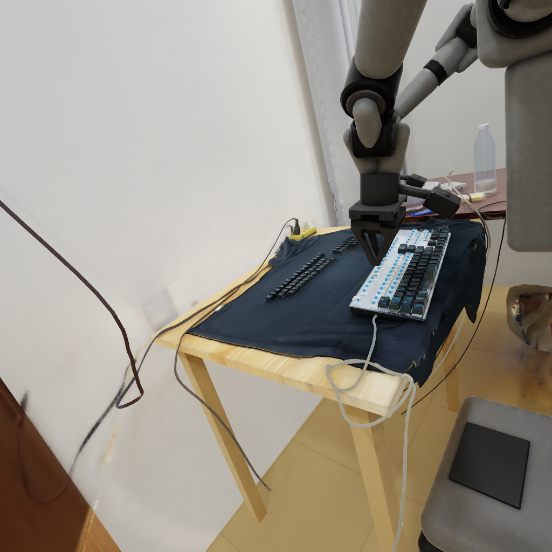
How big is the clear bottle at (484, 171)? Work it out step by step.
True size ≈ 20.3 cm
Edge pixels: (483, 129), (485, 196)
Size in pixels = √((485 - 483)² + (196 - 129)²) = 67 px
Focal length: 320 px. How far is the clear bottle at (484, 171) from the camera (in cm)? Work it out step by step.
Depth = focal length × true size / size in pixels = 320 × 20.3 / 67 = 97.0 cm
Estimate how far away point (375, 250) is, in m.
0.550
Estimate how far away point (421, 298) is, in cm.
57.7
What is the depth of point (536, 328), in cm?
139.1
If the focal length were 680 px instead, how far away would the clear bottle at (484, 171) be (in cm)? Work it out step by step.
Depth = focal length × true size / size in pixels = 680 × 20.3 / 67 = 206.0 cm
